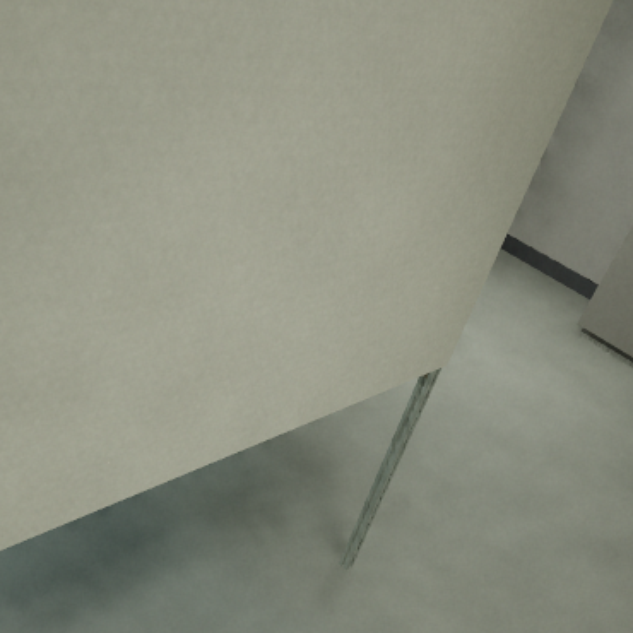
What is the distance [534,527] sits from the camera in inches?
91.53

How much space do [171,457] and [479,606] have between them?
126.8 centimetres

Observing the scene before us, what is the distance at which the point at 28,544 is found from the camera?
1728 mm

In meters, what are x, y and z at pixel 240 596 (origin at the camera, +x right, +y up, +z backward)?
(-0.194, -0.717, -1.766)

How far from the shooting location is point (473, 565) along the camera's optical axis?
209.5cm

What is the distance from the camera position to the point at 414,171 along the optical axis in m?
1.149

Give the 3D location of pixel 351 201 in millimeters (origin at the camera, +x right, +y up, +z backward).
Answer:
(48, 155, -1069)

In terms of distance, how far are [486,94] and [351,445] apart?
4.869 feet

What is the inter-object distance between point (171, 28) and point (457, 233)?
2.449 feet

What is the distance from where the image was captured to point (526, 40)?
3.890ft

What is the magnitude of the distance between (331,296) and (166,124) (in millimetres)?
455

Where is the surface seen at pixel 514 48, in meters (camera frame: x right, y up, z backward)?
(0.288, 0.383, -1.174)

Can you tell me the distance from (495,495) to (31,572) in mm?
1502

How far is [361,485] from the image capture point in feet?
7.482

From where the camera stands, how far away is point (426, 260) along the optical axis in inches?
52.08

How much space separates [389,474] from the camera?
177.8 centimetres

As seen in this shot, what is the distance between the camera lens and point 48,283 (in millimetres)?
756
